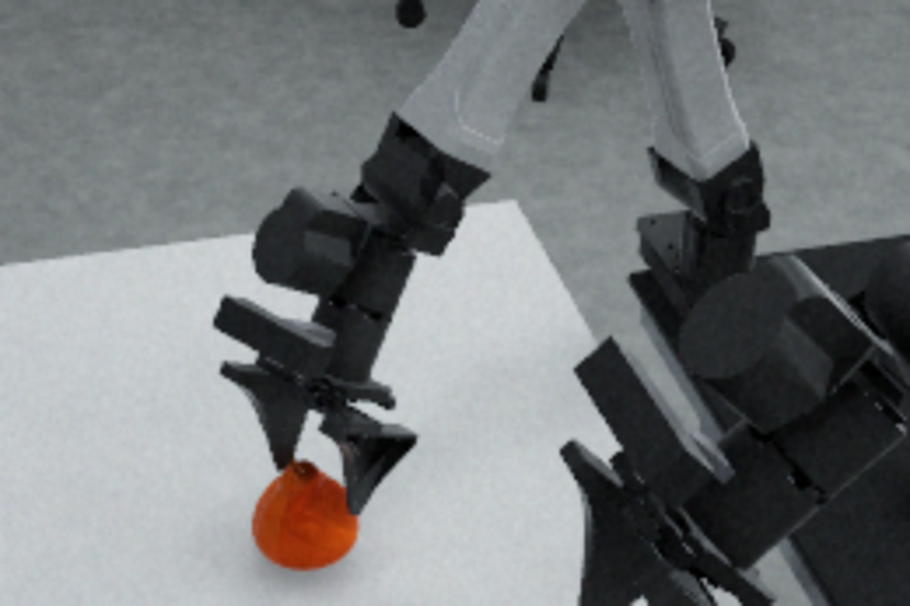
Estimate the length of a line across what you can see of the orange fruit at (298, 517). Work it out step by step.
Real size: about 8.2 cm
Endpoints: (262, 491), (348, 553)
Size in pixels = sqrt((348 - 262)^2 + (553 - 491)^2) = 106 px
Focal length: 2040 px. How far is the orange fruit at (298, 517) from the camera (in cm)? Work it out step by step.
Distance from the camera = focal length * real size / size in pixels = 2040 * 8.2 / 106 = 157.8 cm
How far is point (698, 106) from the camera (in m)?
1.587
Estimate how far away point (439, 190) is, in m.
1.460
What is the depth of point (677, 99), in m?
1.573
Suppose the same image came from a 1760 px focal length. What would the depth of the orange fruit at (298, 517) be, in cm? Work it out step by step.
Distance from the camera = focal length * real size / size in pixels = 1760 * 8.2 / 106 = 136.2 cm
